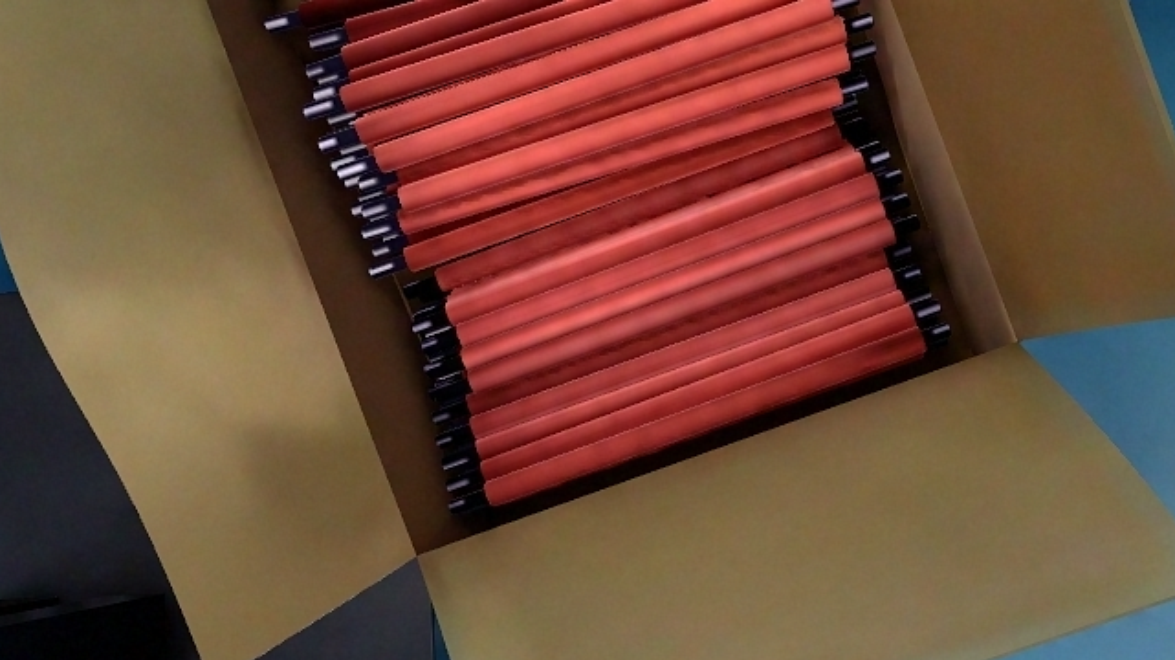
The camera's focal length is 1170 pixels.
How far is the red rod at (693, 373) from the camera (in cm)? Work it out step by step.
Real span ≈ 26.7 cm
Edges: (441, 464), (929, 289)
Apparent span = √((929 - 441)² + (464 - 289)²) = 518 px
Distance from the camera = focal length · real span / apparent span = 1170 · 26.7 / 518 = 60.3 cm
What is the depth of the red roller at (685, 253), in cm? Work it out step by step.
Real span ≈ 26.7 cm
Edges: (423, 350), (901, 174)
Apparent span = √((901 - 423)² + (350 - 174)²) = 509 px
Distance from the camera = focal length · real span / apparent span = 1170 · 26.7 / 509 = 61.4 cm
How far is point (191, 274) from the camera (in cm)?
52.7
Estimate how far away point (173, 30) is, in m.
0.53
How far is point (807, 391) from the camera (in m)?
0.58
